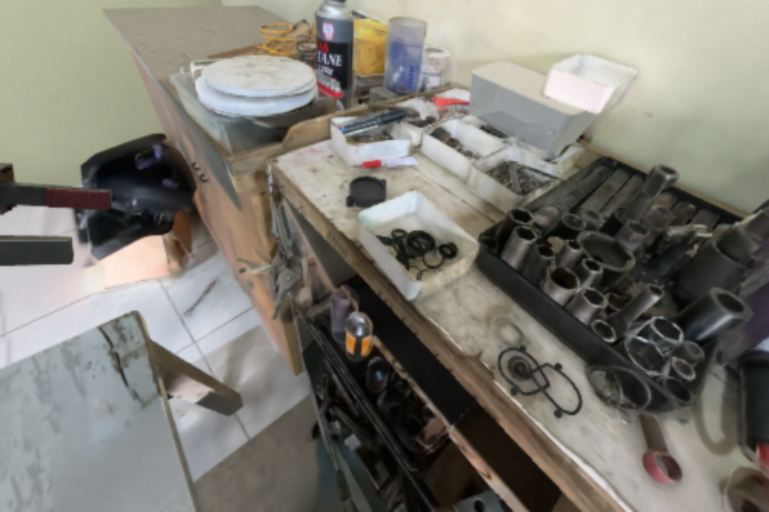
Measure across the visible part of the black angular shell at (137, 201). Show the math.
Real size ~ 30.4 cm
Edges: (115, 146), (151, 236)
Apparent size = sqrt((151 - 115)**2 + (236 - 146)**2) = 97 px
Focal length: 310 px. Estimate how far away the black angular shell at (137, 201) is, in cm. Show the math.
Depth = focal length * real size / apparent size = 310 * 30.4 / 97 = 97.2 cm
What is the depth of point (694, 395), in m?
0.244
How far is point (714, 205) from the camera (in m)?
0.433
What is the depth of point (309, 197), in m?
0.424
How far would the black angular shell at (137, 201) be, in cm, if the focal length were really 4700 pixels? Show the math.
Depth = focal length * real size / apparent size = 4700 * 30.4 / 97 = 1473.0 cm
